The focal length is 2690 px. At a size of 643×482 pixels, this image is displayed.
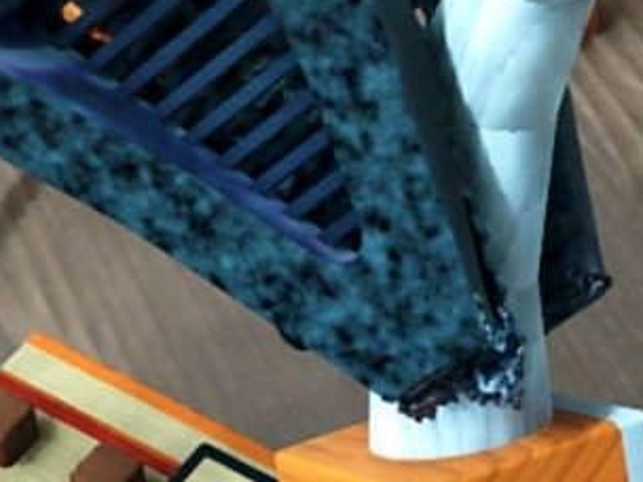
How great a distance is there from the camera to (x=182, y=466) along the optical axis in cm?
60.4

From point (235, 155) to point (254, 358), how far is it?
1.599 ft

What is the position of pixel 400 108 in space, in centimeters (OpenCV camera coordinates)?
(0.8, -1.3, 27.4)

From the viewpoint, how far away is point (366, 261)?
0.922 ft

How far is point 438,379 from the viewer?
28.8 cm

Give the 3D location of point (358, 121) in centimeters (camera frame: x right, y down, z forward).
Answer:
(0.4, -1.2, 27.6)

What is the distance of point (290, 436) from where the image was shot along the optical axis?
2.472ft

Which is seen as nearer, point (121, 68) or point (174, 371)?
point (121, 68)

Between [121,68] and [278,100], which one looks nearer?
[121,68]

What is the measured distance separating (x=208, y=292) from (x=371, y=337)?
0.510 m

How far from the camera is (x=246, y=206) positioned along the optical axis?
0.286 meters

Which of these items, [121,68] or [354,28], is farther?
[121,68]

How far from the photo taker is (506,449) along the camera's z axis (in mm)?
290

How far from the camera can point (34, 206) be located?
0.822 m

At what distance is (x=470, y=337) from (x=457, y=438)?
0.016 m

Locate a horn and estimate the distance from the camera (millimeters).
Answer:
[567, 464], 289 millimeters

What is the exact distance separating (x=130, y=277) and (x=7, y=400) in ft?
0.574

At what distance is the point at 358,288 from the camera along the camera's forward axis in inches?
11.12
